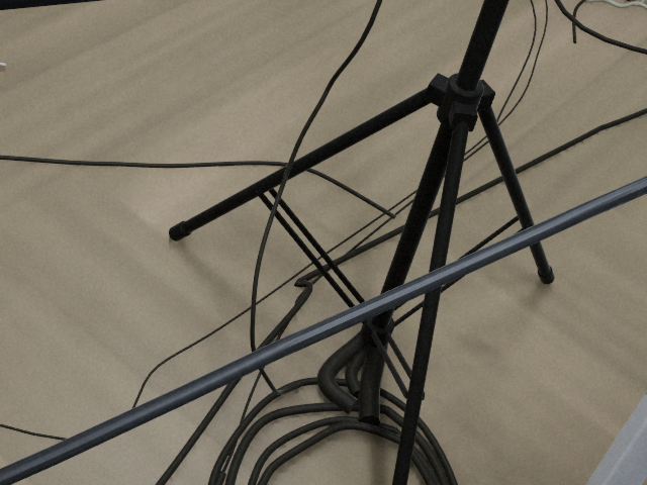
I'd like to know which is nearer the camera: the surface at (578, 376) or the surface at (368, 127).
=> the surface at (368, 127)
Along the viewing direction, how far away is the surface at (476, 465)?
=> 1.41 m
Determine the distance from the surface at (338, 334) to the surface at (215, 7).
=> 0.68 m
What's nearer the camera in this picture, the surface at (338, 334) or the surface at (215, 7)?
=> the surface at (338, 334)
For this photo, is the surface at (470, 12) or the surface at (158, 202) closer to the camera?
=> the surface at (158, 202)
